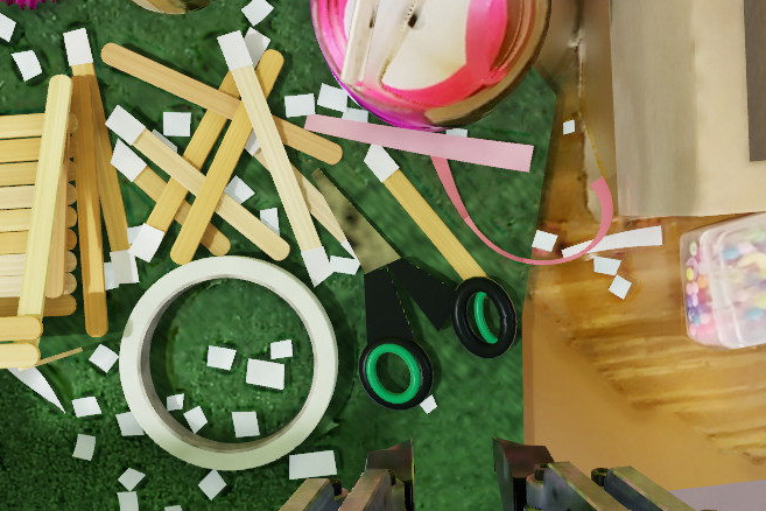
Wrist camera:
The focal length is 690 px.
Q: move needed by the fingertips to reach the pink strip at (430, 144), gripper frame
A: 1 cm left, 11 cm up and 8 cm forward from the fingertips.
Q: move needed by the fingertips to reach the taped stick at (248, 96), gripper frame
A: 9 cm left, 13 cm up and 8 cm forward from the fingertips.
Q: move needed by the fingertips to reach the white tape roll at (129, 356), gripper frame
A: 14 cm left, 2 cm up and 8 cm forward from the fingertips.
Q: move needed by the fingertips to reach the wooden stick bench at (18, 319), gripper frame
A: 17 cm left, 4 cm up and 5 cm forward from the fingertips.
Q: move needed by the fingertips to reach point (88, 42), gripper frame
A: 16 cm left, 16 cm up and 9 cm forward from the fingertips.
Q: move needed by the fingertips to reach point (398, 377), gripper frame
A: 2 cm left, 1 cm up and 9 cm forward from the fingertips.
